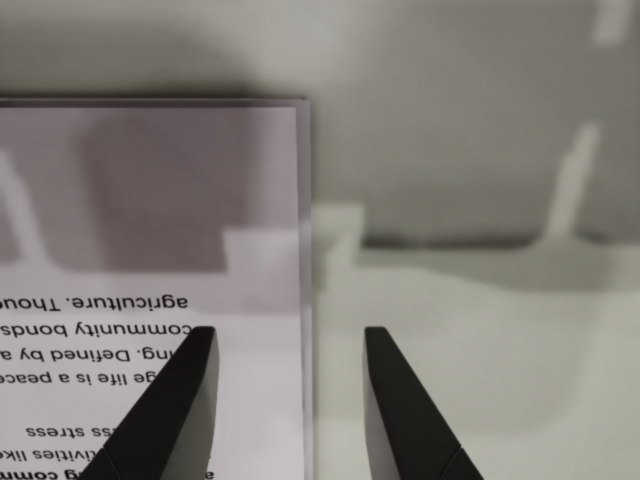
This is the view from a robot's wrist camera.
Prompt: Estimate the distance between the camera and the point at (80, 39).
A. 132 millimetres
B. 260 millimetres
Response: A.

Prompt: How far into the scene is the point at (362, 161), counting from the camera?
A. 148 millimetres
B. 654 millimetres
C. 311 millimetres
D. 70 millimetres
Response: A.

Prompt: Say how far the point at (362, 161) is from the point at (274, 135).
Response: 20 millimetres

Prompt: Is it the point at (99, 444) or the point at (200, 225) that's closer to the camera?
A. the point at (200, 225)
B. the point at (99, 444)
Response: A.

